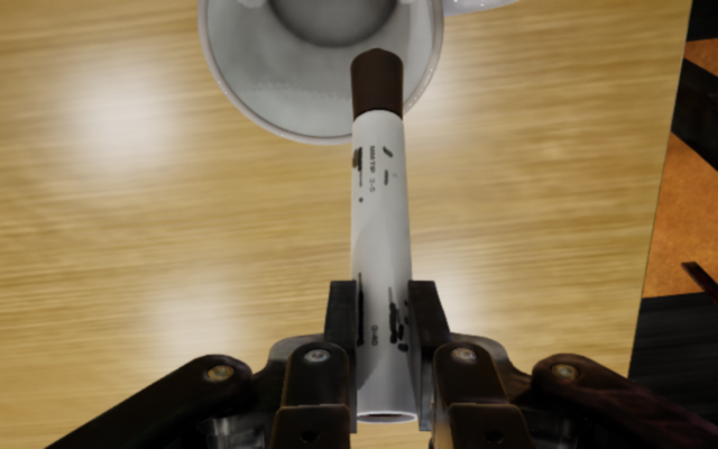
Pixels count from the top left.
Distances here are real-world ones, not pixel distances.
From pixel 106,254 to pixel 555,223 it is 31.4 cm.
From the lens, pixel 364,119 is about 18.4 cm away.
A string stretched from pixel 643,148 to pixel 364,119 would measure 26.5 cm.
